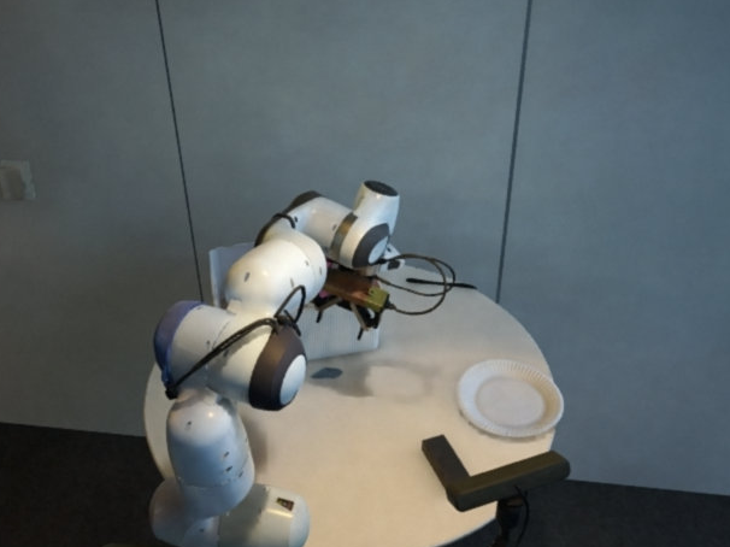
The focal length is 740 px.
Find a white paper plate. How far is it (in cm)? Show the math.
Position in the image: (518, 406)
Edges: (456, 398), (562, 398)
Apparent size = 562 - 456 = 106 px
True size: about 22.6 cm
Distance from the camera = focal length * true size / apparent size = 740 * 22.6 / 106 = 157.8 cm
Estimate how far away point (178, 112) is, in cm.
218.1
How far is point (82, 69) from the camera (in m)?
2.153
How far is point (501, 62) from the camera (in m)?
1.963
